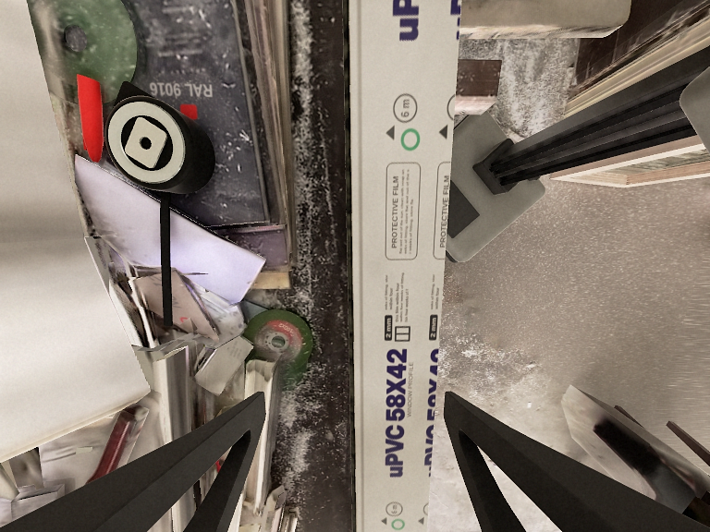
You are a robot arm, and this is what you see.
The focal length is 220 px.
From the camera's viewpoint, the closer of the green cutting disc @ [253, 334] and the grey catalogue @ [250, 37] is the grey catalogue.
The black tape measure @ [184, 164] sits 148 millimeters from the camera.
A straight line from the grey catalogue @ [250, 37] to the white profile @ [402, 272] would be 211 millimeters long.
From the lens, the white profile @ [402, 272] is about 134 millimeters away.
